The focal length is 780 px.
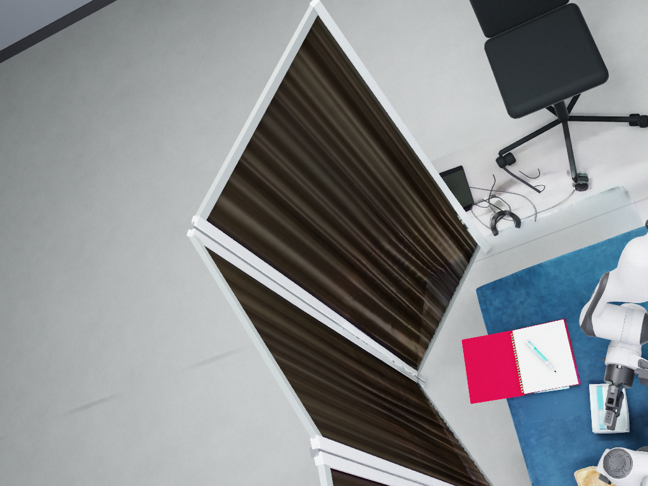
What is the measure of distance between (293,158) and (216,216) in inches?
11.82

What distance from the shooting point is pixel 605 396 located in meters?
2.26

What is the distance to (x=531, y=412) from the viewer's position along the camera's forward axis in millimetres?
2371

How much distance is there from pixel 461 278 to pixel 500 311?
783 millimetres

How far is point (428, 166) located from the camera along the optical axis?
272.9 centimetres

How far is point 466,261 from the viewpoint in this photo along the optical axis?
3293 millimetres

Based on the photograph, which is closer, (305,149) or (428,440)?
(305,149)

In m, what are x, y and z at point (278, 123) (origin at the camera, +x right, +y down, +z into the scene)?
(-0.116, -0.307, 2.014)

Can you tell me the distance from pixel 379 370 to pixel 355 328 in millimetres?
174

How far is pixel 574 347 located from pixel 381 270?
0.69 metres

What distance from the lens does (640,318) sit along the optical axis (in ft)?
6.78

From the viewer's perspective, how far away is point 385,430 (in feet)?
6.92

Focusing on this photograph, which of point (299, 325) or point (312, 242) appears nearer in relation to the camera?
point (299, 325)

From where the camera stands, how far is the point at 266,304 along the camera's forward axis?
2.01 metres

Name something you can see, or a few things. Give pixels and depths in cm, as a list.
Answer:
- folding screen [297, 200]: 218.7 cm
- red spiral notebook [504, 372]: 244.5 cm
- office chair [526, 38]: 315.9 cm

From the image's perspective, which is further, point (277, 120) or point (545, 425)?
point (545, 425)

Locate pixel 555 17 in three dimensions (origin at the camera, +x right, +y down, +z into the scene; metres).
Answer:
(0.928, -0.903, 3.136)

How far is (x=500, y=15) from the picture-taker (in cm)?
313.3
